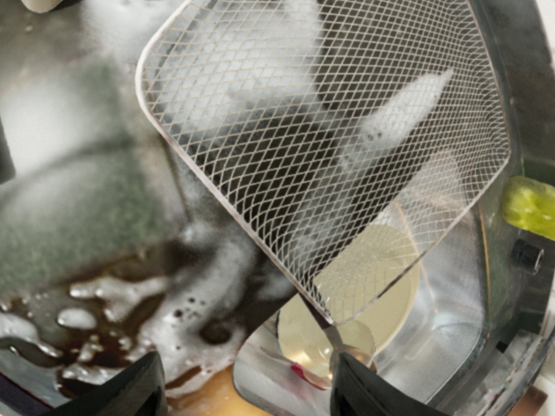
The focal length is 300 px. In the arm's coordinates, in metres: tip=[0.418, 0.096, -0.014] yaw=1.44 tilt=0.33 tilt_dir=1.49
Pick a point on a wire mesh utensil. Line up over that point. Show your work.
Wire mesh utensil: at (146, 51)
Going straight down, the gripper lands at: (204, 279)
Error right in the picture: about -0.025 m
Error up in the picture: about 0.109 m
Picture right, in the arm's axes = (cos(yaw), sin(yaw)) = (cos(1.44), sin(1.44)) = (0.130, 0.991)
Picture up, in the arm's axes = (-sin(yaw), cos(yaw)) = (-0.991, 0.130)
Move = error right * picture right + error up * picture up = -0.025 * (0.130, 0.991) + 0.109 * (-0.991, 0.130) = (-0.111, -0.011) m
Target = tip + move = (0.418, 0.096) + (-0.111, -0.011) = (0.307, 0.085) m
Distance to move = sqrt((-0.111)^2 + (-0.011)^2) = 0.112 m
Lined up to begin with (within 0.02 m)? 0.112 >= 0.02, so no
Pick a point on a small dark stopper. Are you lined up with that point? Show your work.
Small dark stopper: at (524, 251)
Going straight down, the gripper lands at: (204, 279)
Error right in the picture: about 0.411 m
Error up in the picture: about -0.043 m, after correcting for the viewing angle (in raw pixels, the point is above the landing spot)
Picture right, in the arm's axes = (cos(yaw), sin(yaw)) = (cos(1.44), sin(1.44)) = (0.130, 0.991)
Picture up, in the arm's axes = (-sin(yaw), cos(yaw)) = (-0.991, 0.130)
Move = error right * picture right + error up * picture up = 0.411 * (0.130, 0.991) + (-0.043) * (-0.991, 0.130) = (0.096, 0.402) m
Target = tip + move = (0.418, 0.096) + (0.096, 0.402) = (0.514, 0.498) m
Distance to move = sqrt(0.096^2 + 0.402^2) = 0.413 m
Lined up (within 0.02 m)? 0.413 >= 0.02, so no
